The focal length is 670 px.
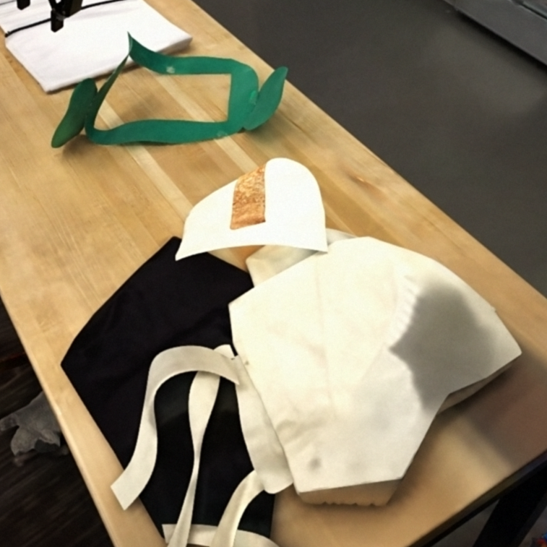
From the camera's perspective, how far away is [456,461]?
0.710 m

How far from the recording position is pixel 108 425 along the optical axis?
2.382 feet

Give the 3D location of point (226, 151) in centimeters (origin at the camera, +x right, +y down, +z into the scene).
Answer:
(-7.5, -19.6, 107.8)

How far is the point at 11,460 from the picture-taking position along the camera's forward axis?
181.0 cm

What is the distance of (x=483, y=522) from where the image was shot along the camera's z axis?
1712 millimetres

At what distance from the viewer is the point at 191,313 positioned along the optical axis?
83.2cm

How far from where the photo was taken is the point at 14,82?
1215mm

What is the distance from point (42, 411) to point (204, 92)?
3.483ft

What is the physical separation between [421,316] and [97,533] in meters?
1.264

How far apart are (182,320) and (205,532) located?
265mm

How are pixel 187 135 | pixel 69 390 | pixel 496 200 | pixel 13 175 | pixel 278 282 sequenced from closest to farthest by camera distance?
pixel 69 390
pixel 278 282
pixel 13 175
pixel 187 135
pixel 496 200

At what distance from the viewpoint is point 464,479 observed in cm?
69.6

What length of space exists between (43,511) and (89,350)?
3.657ft

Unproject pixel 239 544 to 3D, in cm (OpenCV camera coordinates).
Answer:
(-3.2, 25.8, 63.8)

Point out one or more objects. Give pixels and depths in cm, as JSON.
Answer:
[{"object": "cream cloth", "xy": [311, 384], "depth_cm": 72.3}, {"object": "white flat panel", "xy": [229, 215], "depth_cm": 90.1}]

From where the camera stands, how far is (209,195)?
100.0 centimetres

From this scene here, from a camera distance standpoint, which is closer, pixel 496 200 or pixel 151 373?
pixel 151 373

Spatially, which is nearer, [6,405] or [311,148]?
[311,148]
